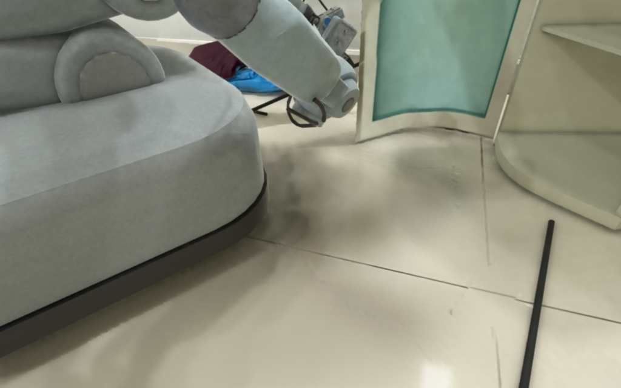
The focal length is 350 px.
the black rod at x=535, y=314 to point x=515, y=81 dist	54 centimeters
the black rod at x=535, y=314 camera depth	50 centimeters
nearest to cam (point x=94, y=263|point x=468, y=225)	Point x=94, y=263
greater camera distance (point x=149, y=334, point x=240, y=13)	Point x=149, y=334
